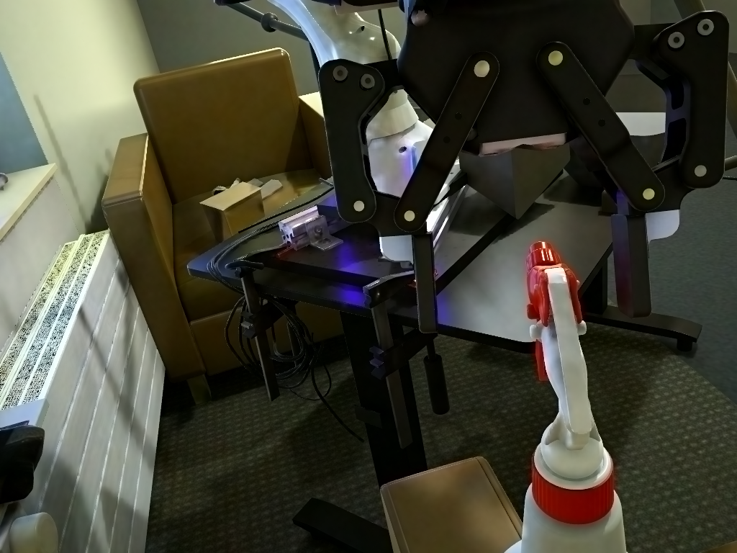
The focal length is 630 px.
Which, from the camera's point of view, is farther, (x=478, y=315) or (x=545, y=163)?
(x=545, y=163)

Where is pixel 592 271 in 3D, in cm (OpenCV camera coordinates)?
(28.5, -0.7, 79.7)

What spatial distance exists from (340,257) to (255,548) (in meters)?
0.855

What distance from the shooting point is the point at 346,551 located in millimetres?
1373

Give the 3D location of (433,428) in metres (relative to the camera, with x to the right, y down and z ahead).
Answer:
(0.173, 0.403, 1.669)

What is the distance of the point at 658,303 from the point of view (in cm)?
199.5

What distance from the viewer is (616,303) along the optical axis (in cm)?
203.5

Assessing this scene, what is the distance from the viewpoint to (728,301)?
1941 mm

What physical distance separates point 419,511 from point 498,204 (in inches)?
20.38

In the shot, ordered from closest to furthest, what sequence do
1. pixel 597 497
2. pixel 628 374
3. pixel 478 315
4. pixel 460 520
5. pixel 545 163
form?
pixel 597 497 → pixel 460 520 → pixel 478 315 → pixel 545 163 → pixel 628 374

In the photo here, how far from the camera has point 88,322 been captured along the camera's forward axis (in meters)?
1.292

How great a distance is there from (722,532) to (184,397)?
4.889ft

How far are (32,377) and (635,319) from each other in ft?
5.040

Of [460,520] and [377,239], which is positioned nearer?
[460,520]

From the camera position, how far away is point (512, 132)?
0.225m

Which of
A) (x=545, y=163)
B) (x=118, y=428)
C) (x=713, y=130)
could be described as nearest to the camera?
(x=713, y=130)

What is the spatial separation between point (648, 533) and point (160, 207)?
158.8 centimetres

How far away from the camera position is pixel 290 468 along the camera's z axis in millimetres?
1629

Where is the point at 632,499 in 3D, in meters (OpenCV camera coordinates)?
(0.575, 0.484, 1.365)

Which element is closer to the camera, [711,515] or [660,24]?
[660,24]

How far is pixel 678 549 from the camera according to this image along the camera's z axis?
1.243 meters

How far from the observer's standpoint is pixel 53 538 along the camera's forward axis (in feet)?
2.616

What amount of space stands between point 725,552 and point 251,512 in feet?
3.505
